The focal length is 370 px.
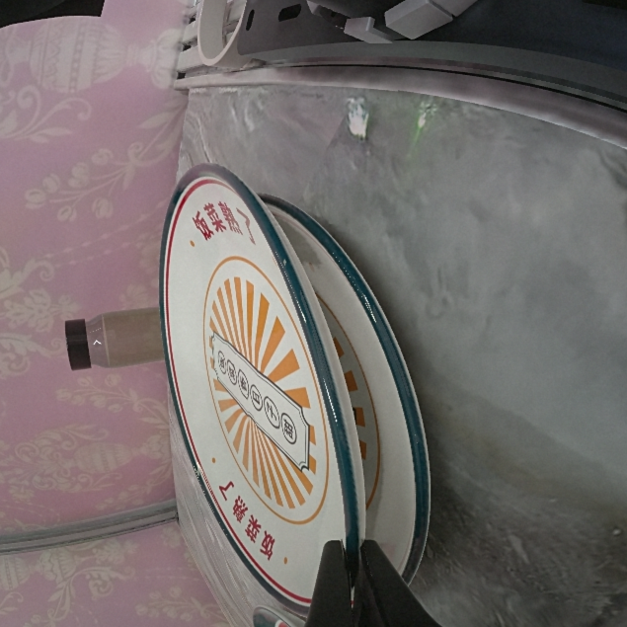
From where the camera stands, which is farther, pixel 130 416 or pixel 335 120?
pixel 130 416

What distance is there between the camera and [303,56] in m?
0.116

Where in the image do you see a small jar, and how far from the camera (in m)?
(140, 338), 0.267 m

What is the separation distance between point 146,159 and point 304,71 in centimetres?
26.0

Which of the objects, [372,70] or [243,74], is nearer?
[372,70]

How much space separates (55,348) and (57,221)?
15.8 centimetres

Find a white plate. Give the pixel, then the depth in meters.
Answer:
(258, 364), 0.149 meters

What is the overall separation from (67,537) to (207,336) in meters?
0.638

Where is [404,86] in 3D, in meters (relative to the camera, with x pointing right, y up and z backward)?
(0.029, 0.071, -0.097)

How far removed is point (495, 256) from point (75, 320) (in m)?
0.289

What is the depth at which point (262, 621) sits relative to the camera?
219 mm

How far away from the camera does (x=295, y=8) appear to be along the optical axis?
3.97 inches

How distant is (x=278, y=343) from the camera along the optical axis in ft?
0.425

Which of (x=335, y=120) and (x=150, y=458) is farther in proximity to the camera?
(x=150, y=458)

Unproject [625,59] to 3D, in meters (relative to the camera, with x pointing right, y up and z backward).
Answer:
(0.050, 0.040, -0.033)

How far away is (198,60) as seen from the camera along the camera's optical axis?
0.239 m

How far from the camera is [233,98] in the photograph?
193 millimetres

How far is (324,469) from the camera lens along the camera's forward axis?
0.380ft

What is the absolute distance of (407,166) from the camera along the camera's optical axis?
0.103 metres
